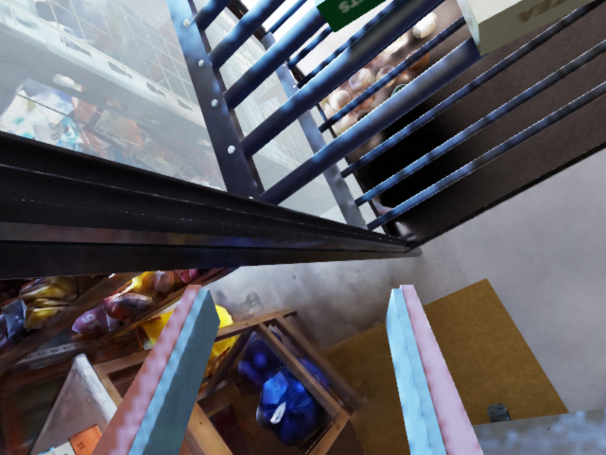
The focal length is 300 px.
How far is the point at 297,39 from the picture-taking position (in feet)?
0.722

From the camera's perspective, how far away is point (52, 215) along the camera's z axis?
3.48 inches

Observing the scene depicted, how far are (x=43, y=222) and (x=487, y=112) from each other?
70.5 centimetres

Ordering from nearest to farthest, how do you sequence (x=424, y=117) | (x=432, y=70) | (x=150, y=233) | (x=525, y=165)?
(x=150, y=233) → (x=432, y=70) → (x=424, y=117) → (x=525, y=165)

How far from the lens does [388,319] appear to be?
0.105 metres

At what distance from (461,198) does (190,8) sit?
0.545m

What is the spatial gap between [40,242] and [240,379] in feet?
3.483

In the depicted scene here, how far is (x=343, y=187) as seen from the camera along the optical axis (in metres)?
0.456

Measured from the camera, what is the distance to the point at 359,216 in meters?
0.434

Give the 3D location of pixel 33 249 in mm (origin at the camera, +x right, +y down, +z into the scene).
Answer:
(-83, 7, 100)

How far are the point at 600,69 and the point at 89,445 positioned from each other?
1.084 meters

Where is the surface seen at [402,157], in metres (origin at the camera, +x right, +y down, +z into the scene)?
(0.234, -0.157, 0.656)

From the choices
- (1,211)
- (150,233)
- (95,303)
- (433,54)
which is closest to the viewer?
(1,211)

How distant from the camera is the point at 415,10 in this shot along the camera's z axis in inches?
6.79

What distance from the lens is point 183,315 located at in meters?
0.095

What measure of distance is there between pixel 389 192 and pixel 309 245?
47.9 centimetres

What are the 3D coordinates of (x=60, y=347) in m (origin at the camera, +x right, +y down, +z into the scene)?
(-0.886, 0.452, 1.171)

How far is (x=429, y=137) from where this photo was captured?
0.630m

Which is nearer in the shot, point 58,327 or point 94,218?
point 94,218

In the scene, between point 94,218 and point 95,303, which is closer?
point 94,218

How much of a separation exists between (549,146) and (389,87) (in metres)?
0.347

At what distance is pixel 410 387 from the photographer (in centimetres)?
7.7

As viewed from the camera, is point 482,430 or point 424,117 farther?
point 482,430
